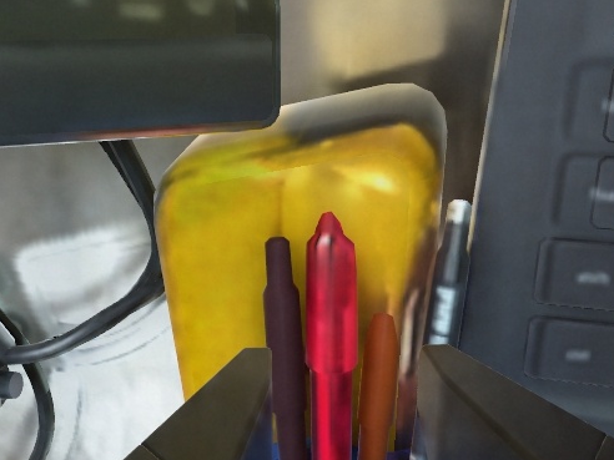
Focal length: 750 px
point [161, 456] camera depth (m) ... 0.072
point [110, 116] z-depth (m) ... 0.117
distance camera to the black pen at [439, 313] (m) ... 0.158
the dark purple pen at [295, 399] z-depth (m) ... 0.161
